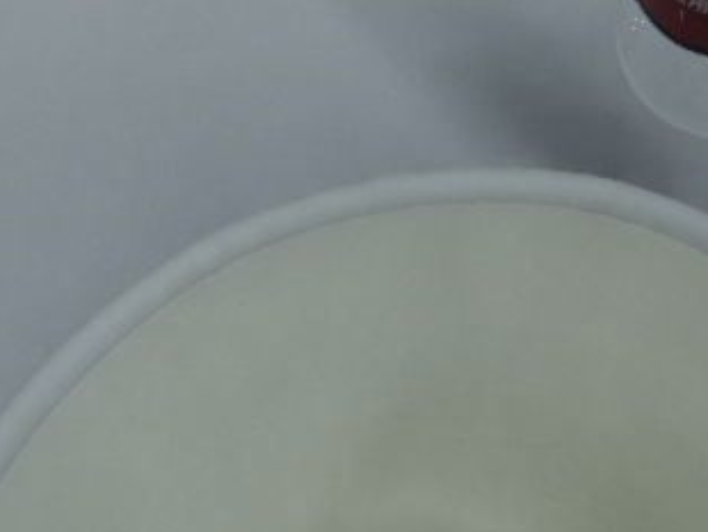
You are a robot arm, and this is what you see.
is the surface at (608,250) more distant from the lens than the surface at (293,144)
no
Looking at this photo, would you say the surface at (626,329) is nearer to the camera than the surface at (142,14)?
yes
So how far away from us is the surface at (553,421) in this picture? Use centimetres. Number only.
10.5
What's the range from the camera to the surface at (195,1)? Use centimetres. Number only.
30.7
What is the Euclidean distance between the surface at (608,250) and the surface at (195,1)? Use centimetres. Number only.
25.6
what is distance between the surface at (293,144) and the surface at (688,163)
Use centimetres. Number only.
11.6
distance camera the surface at (688,163)
Use centimetres. Number only.
25.3
Distance, the surface at (553,421) to the surface at (626,329)? Use centimetres. Number only.
2.3
